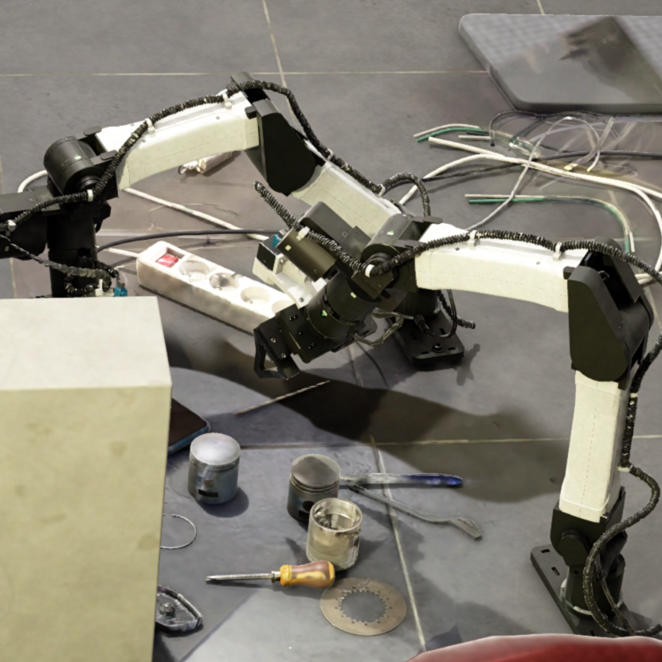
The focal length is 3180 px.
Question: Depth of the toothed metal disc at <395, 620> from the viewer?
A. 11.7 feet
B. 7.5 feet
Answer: A

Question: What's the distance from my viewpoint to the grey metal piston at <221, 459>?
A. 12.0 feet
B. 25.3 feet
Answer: A

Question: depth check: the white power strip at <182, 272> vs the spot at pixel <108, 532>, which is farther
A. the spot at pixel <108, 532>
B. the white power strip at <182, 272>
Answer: B

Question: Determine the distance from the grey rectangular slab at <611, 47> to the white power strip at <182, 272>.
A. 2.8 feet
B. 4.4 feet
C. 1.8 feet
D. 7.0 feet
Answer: A

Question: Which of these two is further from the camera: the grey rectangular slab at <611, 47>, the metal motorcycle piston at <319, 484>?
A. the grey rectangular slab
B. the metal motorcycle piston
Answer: A

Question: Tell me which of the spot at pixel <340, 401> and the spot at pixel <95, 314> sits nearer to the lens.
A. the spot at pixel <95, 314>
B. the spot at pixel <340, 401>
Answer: A

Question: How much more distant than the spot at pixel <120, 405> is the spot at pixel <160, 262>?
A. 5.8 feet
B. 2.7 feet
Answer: B

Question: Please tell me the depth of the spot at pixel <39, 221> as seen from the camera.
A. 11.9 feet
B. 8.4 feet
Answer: A

